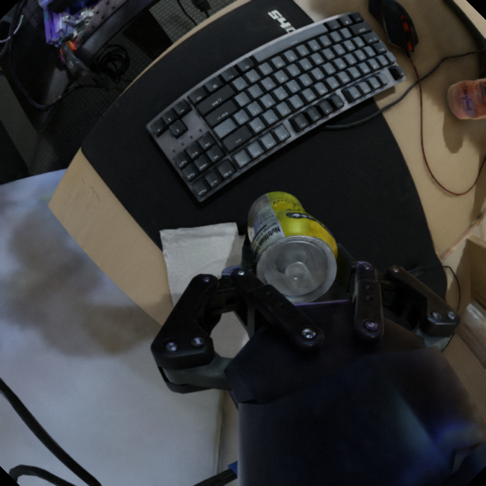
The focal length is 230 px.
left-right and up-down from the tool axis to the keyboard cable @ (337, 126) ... right: 90 mm; up: 117 mm
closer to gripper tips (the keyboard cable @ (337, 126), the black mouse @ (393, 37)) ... the keyboard cable
